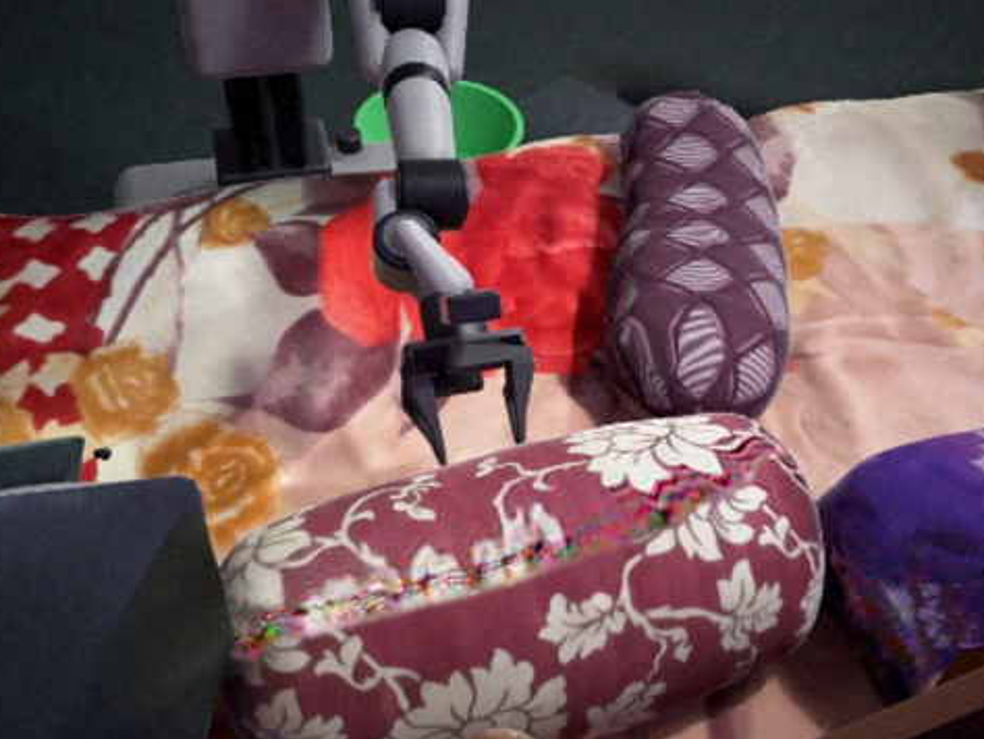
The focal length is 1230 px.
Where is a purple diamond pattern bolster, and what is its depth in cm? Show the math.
Position in the image: (702, 289)
Edges: (615, 256), (786, 256)
Size in the image = 786 - 615 = 171 px
True size: about 17.8 cm
Depth = focal length * true size / size in the image = 1230 * 17.8 / 171 = 128.0 cm
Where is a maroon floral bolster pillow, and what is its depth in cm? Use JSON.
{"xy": [571, 600], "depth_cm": 86.8}
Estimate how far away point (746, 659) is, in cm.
94.2
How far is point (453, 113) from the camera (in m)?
2.22
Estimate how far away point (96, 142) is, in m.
2.23
